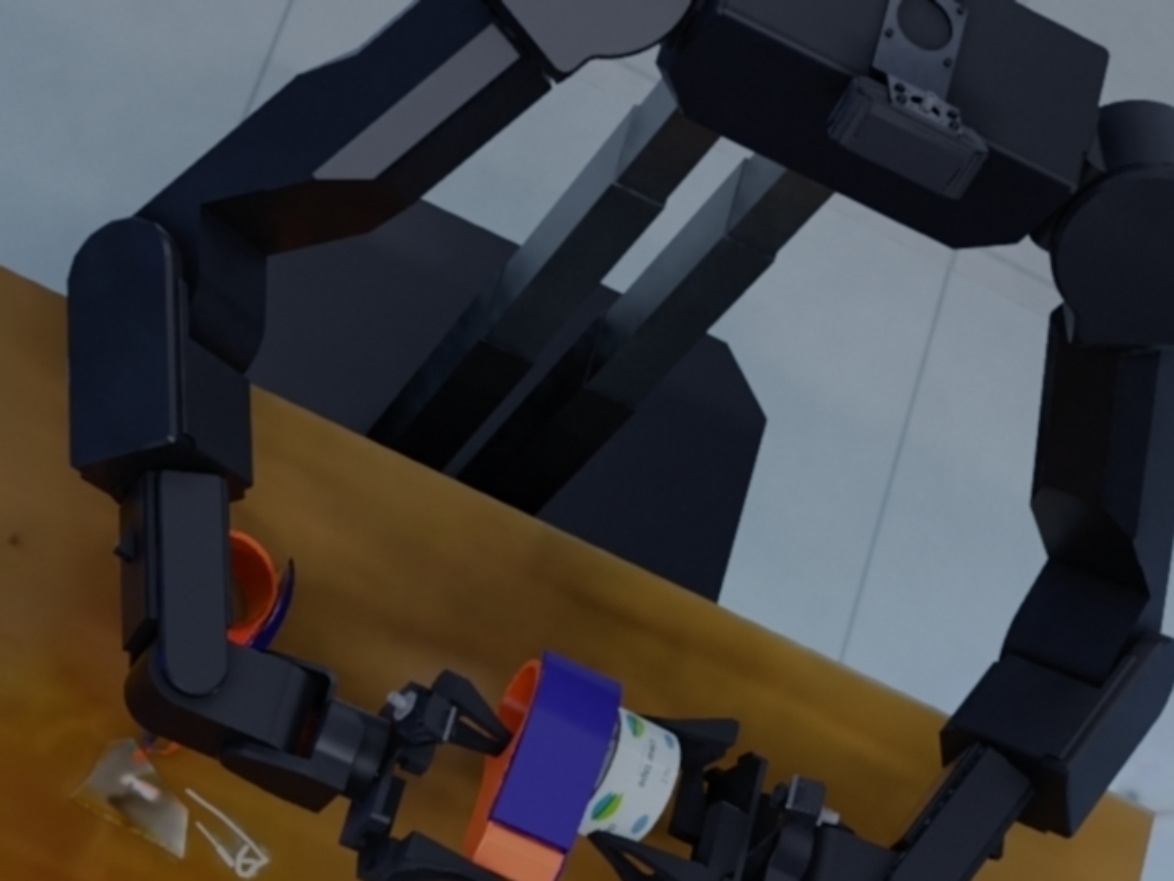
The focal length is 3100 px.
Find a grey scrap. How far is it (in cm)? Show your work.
Pixel: (144, 806)
Edges: (94, 765), (187, 813)
Apparent size = √((187 - 94)² + (813 - 765)²) = 105 px
True size ≈ 7.1 cm
Depth = focal length · true size / apparent size = 3100 · 7.1 / 105 = 209.6 cm
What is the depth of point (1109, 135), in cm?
201.8
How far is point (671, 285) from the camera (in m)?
2.409
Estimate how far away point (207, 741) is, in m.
1.966
